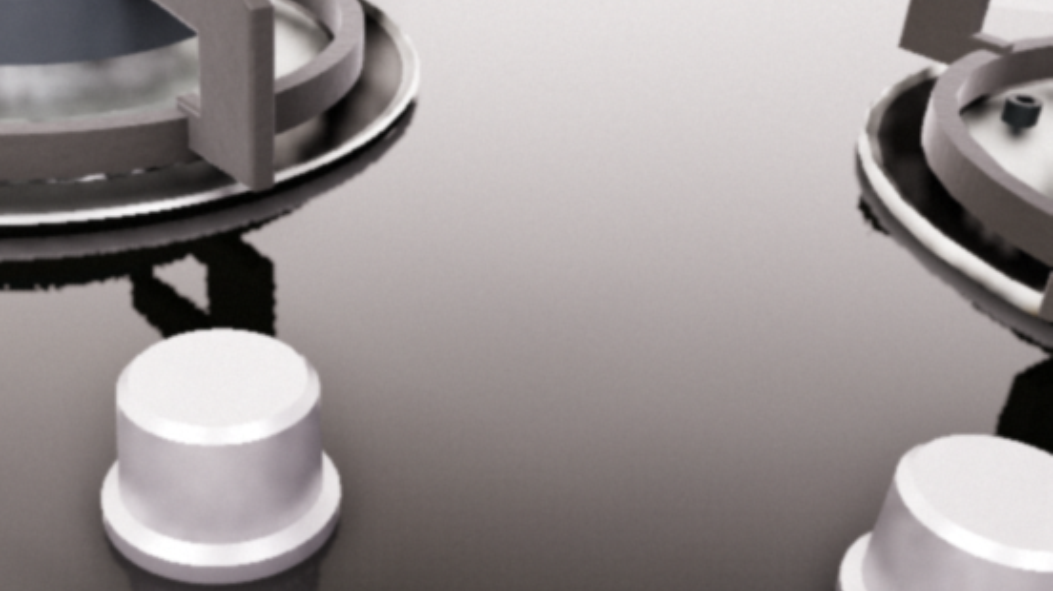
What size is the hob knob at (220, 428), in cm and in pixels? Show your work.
True size ≈ 4.4 cm
Edge pixels: (220, 329), (220, 583)
Size in pixels = 583 - 329 = 254 px
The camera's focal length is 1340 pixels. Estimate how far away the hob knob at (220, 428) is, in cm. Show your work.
Depth = focal length × true size / size in pixels = 1340 × 4.4 / 254 = 23.2 cm
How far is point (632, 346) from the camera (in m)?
0.292
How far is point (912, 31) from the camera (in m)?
0.440
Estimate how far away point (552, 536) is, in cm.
23.6
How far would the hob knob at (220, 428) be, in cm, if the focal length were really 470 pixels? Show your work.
Depth = focal length × true size / size in pixels = 470 × 4.4 / 254 = 8.1 cm
